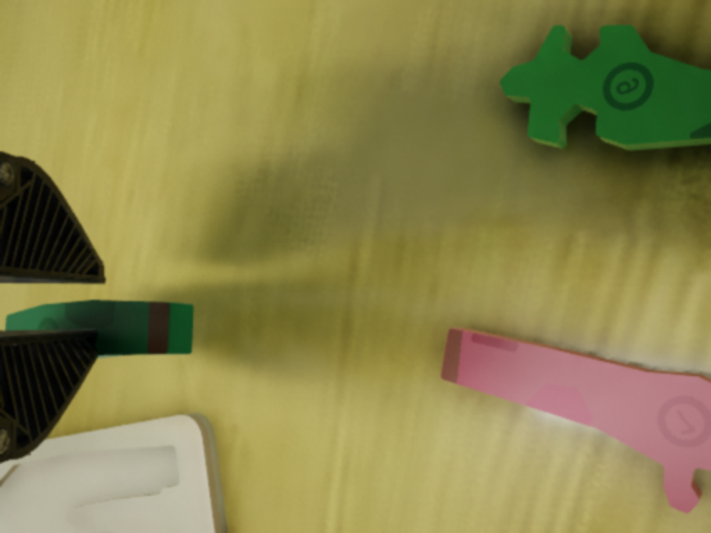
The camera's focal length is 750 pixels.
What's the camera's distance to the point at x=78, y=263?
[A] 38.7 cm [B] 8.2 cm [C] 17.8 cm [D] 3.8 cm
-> [C]
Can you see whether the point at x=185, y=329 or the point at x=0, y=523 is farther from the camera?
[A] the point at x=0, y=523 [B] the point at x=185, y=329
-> [A]
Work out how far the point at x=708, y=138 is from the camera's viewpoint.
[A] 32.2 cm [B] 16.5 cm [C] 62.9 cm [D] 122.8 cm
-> [B]
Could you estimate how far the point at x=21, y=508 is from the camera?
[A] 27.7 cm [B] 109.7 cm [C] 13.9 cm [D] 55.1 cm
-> [A]
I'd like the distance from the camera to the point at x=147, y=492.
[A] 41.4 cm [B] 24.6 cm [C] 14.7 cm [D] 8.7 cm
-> [B]
